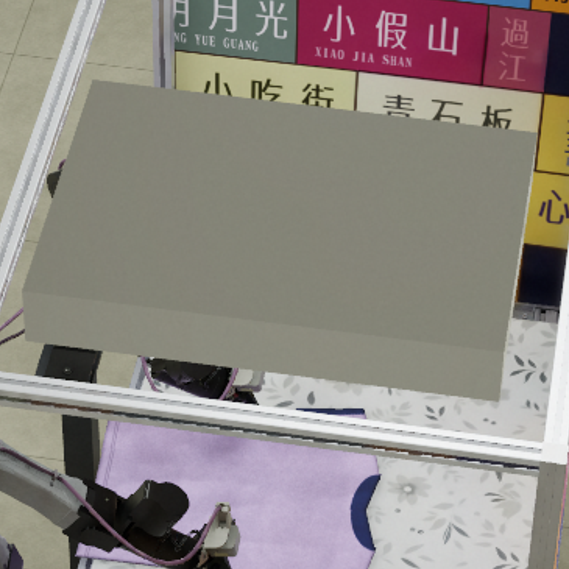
In this picture, how far from the camera is the spot at x=530, y=370? In meters, please. A rough figure will do. Number only.
Answer:
4.7
At what distance from the camera does the spot at x=261, y=22 appear? In meters, please. A rough figure will do. Number only.
Answer:
4.5
camera to the spot at x=75, y=77 distance pls
In meters, please. A rough figure will do. Number only.
Answer:
3.8
What's the range from the camera to the spot at x=80, y=485? In meters, please. A rough figure will do. Number only.
Answer:
4.0
